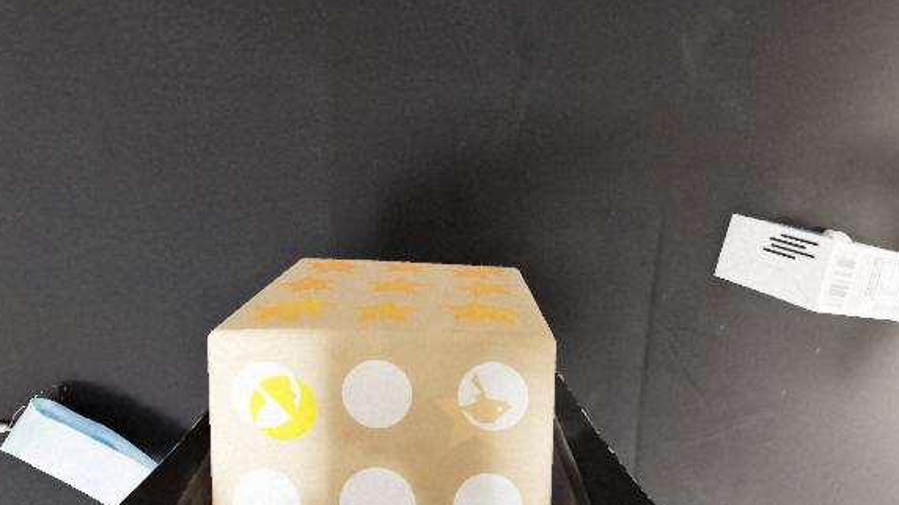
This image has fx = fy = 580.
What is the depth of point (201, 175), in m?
0.235
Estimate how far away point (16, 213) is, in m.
0.213
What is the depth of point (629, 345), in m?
0.350
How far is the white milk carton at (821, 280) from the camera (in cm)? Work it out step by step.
Physical span ≈ 4.5 cm
Edge pixels: (812, 311), (836, 231)
Apparent span = sqrt((836 - 812)^2 + (311 - 231)^2) = 84 px
Depth = focal length * physical span / apparent span = 580 * 4.5 / 84 = 31.1 cm
